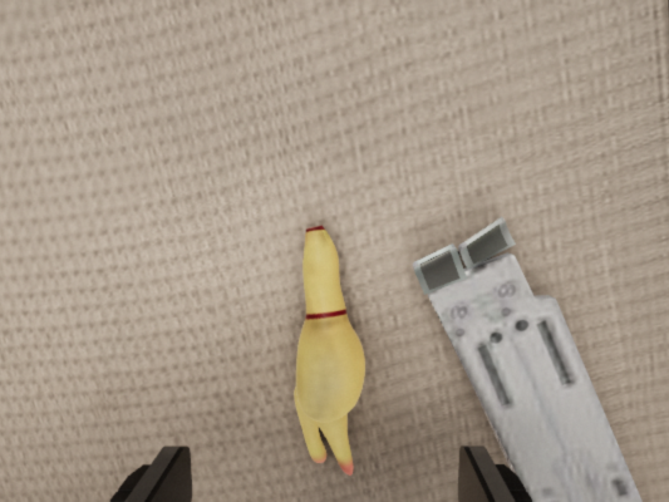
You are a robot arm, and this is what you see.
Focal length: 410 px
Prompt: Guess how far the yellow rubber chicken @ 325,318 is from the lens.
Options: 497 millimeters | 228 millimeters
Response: 228 millimeters

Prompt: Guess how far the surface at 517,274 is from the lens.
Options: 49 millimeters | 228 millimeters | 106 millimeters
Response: 228 millimeters

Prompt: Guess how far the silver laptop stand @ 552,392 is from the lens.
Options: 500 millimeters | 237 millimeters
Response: 237 millimeters

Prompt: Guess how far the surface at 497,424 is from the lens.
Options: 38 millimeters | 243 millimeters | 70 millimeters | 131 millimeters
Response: 243 millimeters

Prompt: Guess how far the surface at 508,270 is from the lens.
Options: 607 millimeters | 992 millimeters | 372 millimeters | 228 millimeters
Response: 228 millimeters

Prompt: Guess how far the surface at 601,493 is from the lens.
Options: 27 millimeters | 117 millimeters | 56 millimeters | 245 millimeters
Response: 245 millimeters

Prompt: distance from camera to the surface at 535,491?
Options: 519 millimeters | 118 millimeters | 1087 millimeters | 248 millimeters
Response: 248 millimeters

